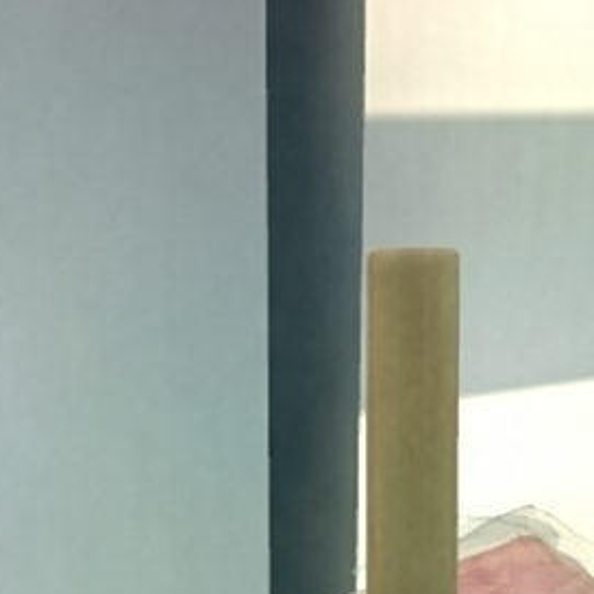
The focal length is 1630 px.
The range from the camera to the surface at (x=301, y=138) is 0.959 m.
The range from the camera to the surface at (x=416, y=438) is 0.130 m.
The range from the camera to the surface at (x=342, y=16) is 0.954 m.
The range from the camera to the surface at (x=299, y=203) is 0.969 m.
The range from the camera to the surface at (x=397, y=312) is 0.130 m.
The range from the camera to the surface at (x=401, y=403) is 0.130 m.
